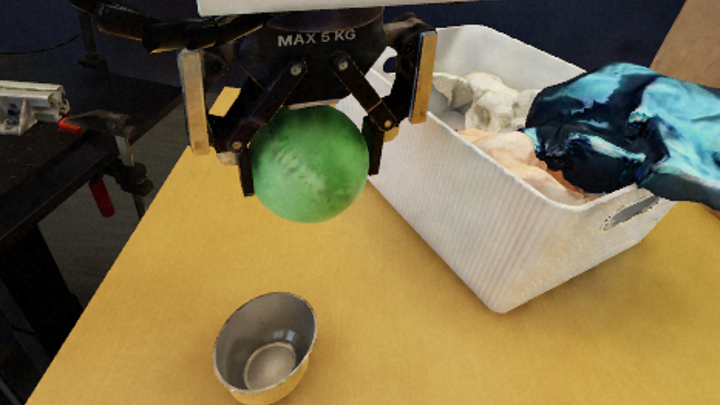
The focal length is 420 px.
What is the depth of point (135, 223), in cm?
149.1
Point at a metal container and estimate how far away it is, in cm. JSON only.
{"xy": [264, 331], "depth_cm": 39.1}
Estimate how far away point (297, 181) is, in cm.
24.8
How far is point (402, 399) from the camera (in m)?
0.363
